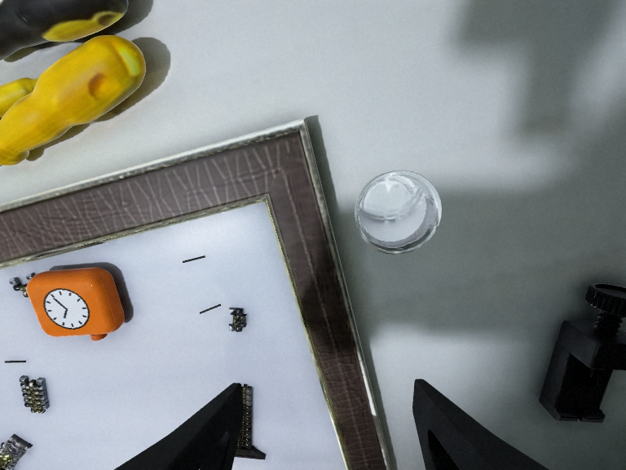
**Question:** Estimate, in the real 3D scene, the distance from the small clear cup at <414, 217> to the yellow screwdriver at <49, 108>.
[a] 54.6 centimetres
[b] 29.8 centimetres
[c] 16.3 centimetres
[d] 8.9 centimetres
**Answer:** c

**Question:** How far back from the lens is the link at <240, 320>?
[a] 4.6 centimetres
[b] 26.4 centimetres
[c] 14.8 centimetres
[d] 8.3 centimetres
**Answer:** c

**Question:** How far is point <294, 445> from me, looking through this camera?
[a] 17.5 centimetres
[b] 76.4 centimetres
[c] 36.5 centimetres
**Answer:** a

